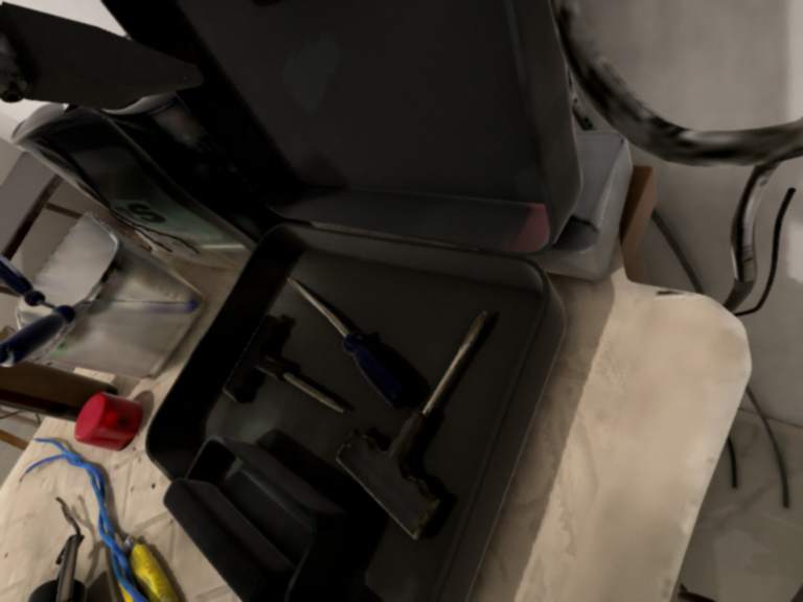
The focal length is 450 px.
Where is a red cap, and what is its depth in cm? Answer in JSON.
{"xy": [120, 416], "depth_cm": 48.2}
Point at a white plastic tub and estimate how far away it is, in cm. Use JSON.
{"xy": [133, 294], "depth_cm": 46.9}
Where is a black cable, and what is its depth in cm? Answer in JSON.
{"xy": [677, 137], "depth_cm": 12.8}
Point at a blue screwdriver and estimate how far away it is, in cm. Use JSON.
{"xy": [40, 334], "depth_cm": 37.1}
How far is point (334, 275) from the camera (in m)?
0.430
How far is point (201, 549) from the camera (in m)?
0.291
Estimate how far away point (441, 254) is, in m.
0.324
